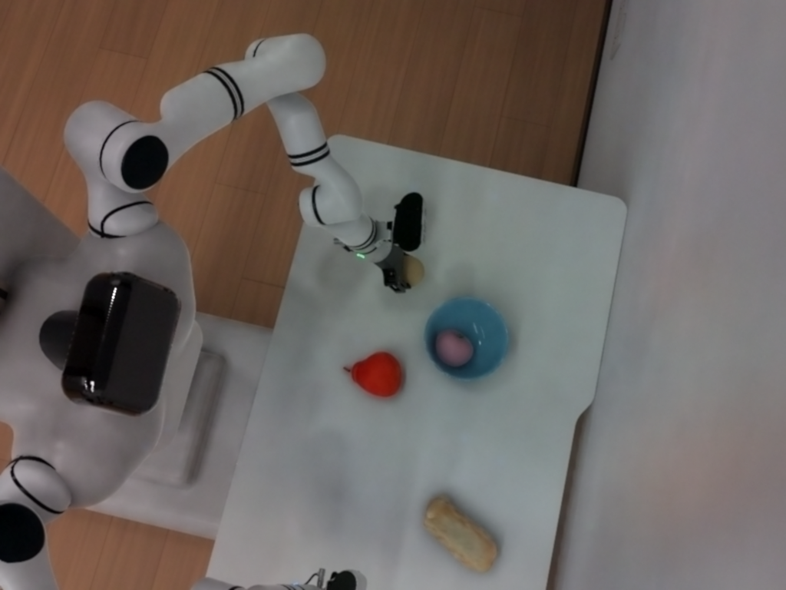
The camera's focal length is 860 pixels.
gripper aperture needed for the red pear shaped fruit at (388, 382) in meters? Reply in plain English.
The breadth of the red pear shaped fruit at (388, 382) is about 0.08 metres.
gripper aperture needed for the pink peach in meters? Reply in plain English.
The breadth of the pink peach is about 0.07 metres.
